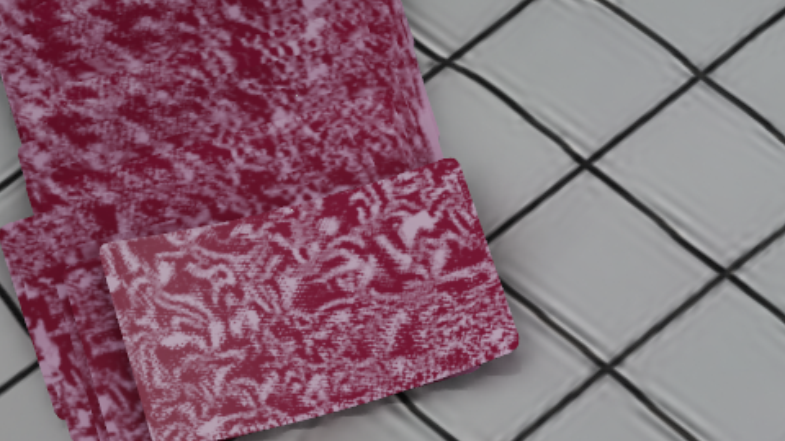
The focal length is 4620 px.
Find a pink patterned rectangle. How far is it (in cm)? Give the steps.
Pixel: (247, 293)
Edges: (127, 351), (491, 259)
Apparent size = √((491 - 127)² + (351 - 259)²) = 375 px
Real size ≈ 8.8 cm
Distance from the camera = focal length · real size / apparent size = 4620 · 8.8 / 375 = 108.4 cm
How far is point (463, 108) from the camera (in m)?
1.125
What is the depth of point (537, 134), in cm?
111.9
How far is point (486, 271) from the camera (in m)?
1.086
